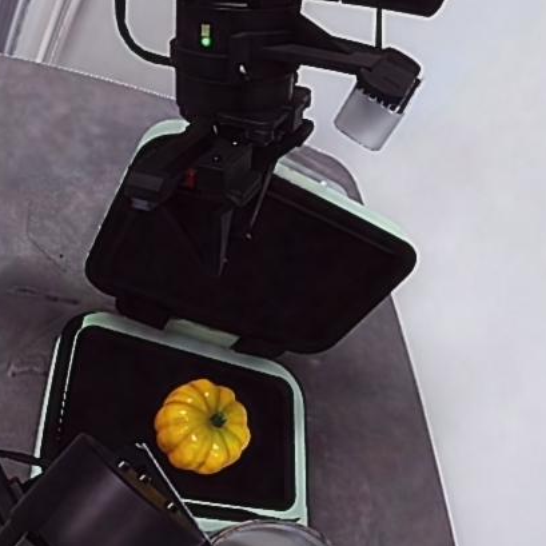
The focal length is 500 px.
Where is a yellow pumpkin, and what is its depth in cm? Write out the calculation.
Position in the image: (194, 419)
Edges: (175, 389), (228, 465)
Size in the image = √((228 − 175)² + (465 − 389)²) = 93 px
Actual size ≈ 7.9 cm
Depth = focal length × actual size ÷ size in the image = 500 × 7.9 ÷ 93 = 42.5 cm
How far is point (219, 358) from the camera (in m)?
0.50
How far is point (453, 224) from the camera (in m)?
0.72
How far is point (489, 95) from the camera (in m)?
0.67
